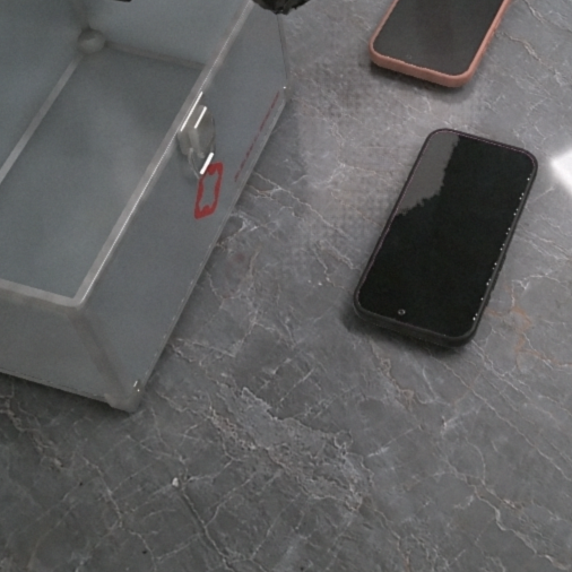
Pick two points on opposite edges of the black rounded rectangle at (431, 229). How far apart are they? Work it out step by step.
True size ≈ 7.7 cm
Endpoints: (390, 214), (506, 258)
Apparent size = √((506 − 390)² + (258 − 214)²) = 124 px
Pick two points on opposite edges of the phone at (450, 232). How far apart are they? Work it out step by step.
True size ≈ 7.0 cm
Endpoints: (395, 211), (500, 252)
Apparent size = √((500 − 395)² + (252 − 211)²) = 113 px
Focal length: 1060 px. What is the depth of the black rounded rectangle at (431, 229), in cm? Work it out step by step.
Depth = focal length × true size ÷ apparent size = 1060 × 7.7 ÷ 124 = 65.8 cm
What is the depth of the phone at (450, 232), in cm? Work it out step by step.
Depth = focal length × true size ÷ apparent size = 1060 × 7.0 ÷ 113 = 65.7 cm
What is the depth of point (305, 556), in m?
0.549
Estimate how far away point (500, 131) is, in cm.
70.2
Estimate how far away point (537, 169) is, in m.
0.674
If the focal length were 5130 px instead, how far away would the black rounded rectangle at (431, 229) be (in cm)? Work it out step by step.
Depth = focal length × true size ÷ apparent size = 5130 × 7.7 ÷ 124 = 318.6 cm
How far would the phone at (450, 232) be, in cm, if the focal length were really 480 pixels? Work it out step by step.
Depth = focal length × true size ÷ apparent size = 480 × 7.0 ÷ 113 = 29.7 cm
